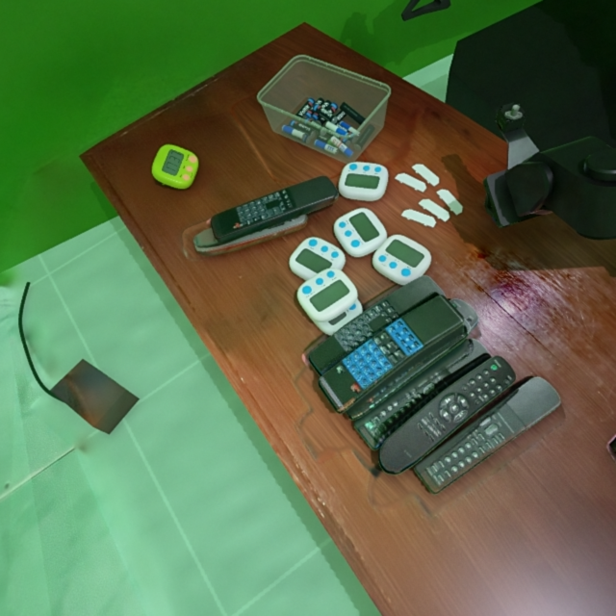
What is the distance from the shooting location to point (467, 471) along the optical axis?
1.832ft

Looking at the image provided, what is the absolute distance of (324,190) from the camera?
0.751m

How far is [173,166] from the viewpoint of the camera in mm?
825

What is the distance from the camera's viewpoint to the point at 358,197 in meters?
0.767

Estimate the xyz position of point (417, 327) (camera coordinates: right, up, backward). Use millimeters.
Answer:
(133, -24, -598)

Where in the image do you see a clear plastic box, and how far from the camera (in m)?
(287,83), 0.853 m

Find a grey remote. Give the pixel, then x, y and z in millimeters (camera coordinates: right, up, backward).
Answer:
(450, 469), at (163, -184, -561)

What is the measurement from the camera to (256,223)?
0.734 meters

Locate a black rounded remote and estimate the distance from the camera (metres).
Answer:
[412, 432], 0.567 metres

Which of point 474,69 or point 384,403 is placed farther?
point 474,69

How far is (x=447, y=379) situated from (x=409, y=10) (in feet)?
1.940

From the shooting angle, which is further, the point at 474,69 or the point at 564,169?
the point at 474,69

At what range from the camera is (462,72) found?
0.979m

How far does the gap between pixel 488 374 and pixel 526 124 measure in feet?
1.802

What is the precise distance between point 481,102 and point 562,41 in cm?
22.2

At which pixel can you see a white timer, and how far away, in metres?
(327,290), 0.668 metres

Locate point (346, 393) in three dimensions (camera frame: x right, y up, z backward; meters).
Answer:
(0.046, -0.102, -0.590)

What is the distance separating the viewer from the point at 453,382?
0.605 m

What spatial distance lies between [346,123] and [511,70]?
385 millimetres

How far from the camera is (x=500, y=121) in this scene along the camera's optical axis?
60.3 cm

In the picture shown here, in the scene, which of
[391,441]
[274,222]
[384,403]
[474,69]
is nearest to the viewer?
[391,441]
